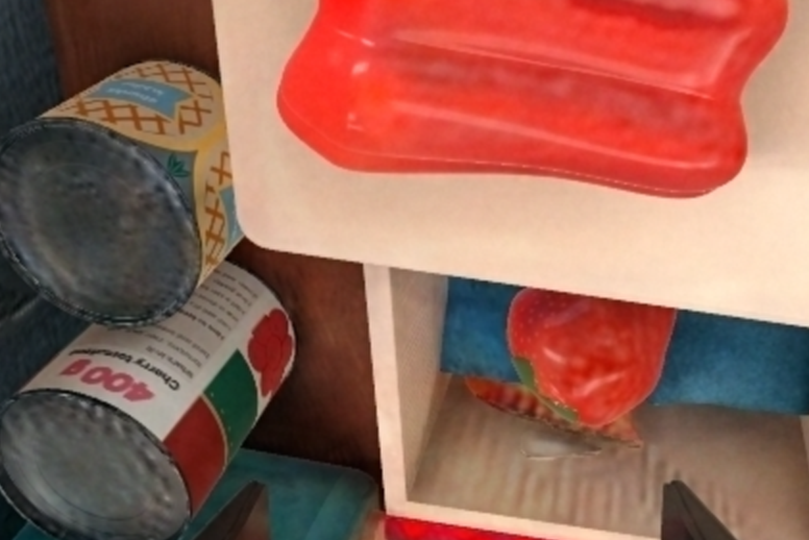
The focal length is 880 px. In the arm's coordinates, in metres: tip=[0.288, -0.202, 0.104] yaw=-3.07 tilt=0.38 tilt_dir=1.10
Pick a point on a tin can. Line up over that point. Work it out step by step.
Tin can: pixel (106, 195)
Spot straight below the gripper: (551, 213)
Offset right in the image ≈ -0.122 m
Offset up in the image ≈ -0.005 m, after correcting for the viewing angle (in raw pixels, the point is above the landing spot)
Image right, in the arm's axes = (cos(yaw), sin(yaw)) = (cos(-3.07), sin(-3.07)) = (-0.997, -0.072)
Image up, in the arm's axes = (-sin(yaw), cos(yaw)) = (0.072, -0.997)
Move = offset right × image right + offset up × image up = -0.122 × (-0.997, -0.072) + (-0.005) × (0.072, -0.997) = (0.121, 0.014) m
Target = tip + move = (0.288, -0.202) + (0.121, 0.014) = (0.409, -0.188) m
Length of the move = √(0.121² + 0.014²) = 0.122 m
Lined up already (within 0.02 m)? 0.122 ≥ 0.02, so no
